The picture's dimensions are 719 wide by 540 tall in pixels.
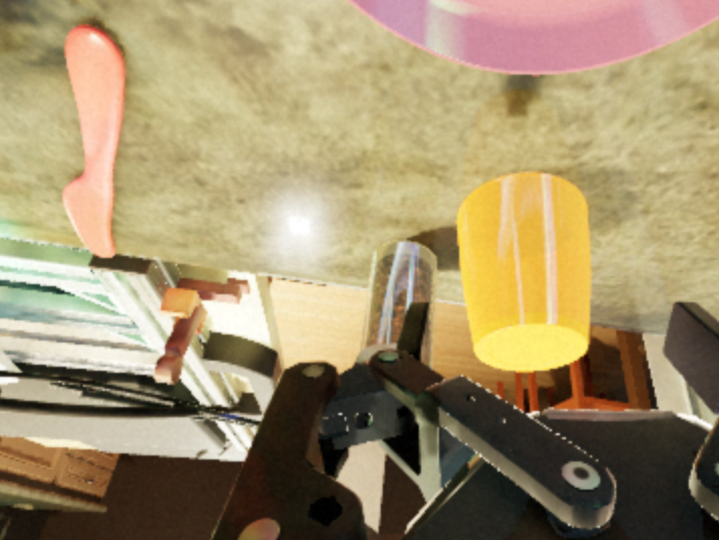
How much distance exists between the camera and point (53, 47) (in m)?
0.21

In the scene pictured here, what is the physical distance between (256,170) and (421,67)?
105mm

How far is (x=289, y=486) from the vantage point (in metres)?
0.07

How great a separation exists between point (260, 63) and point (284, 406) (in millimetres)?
152

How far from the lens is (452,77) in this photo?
0.604 feet

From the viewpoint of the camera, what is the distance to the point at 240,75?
0.20m

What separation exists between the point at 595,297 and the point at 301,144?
0.738 feet

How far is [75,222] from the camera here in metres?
0.30

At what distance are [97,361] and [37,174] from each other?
31.9 cm

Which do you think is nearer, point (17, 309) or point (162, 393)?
point (17, 309)

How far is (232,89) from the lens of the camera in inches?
8.32

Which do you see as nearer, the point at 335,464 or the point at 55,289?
the point at 335,464

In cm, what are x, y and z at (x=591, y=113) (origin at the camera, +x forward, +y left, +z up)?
(18.2, -10.4, 6.9)

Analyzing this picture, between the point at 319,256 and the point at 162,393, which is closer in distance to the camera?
the point at 319,256

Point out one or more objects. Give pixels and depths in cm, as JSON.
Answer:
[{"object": "coral knife", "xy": [107, 87], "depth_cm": 21.8}, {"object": "orange cup", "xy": [516, 212], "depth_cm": 20.4}]

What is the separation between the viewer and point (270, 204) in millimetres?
268

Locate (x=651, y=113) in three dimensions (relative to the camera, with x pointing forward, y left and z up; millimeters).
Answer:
(175, -130, 69)

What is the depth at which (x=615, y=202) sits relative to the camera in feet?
0.72
